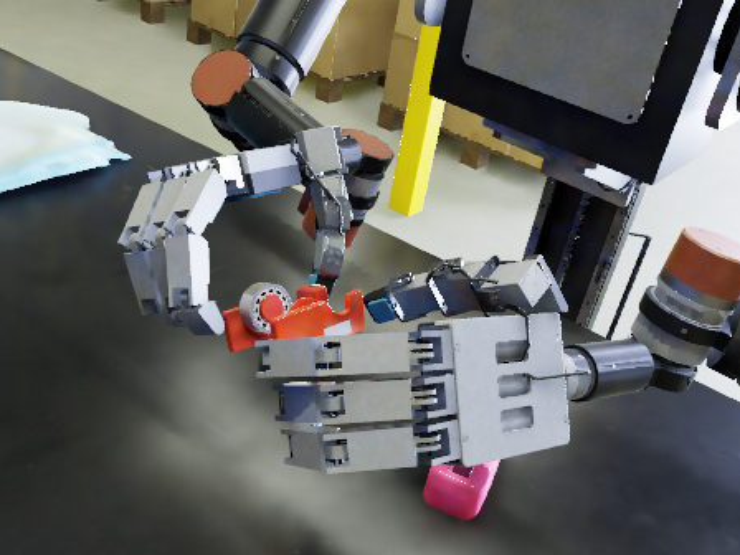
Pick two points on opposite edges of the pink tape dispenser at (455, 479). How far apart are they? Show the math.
Physical size ≈ 5.6 cm
Edges: (429, 469), (487, 492)
Size in pixels = √((487 − 429)² + (492 − 469)²) = 62 px
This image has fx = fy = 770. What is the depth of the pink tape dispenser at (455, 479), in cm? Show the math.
Depth = focal length × physical size / size in pixels = 770 × 5.6 / 62 = 69.5 cm
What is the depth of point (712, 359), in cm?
67.0
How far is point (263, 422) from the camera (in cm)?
77.0
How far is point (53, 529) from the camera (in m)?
0.623
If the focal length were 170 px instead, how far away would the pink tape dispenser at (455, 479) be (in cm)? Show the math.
Depth = focal length × physical size / size in pixels = 170 × 5.6 / 62 = 15.4 cm
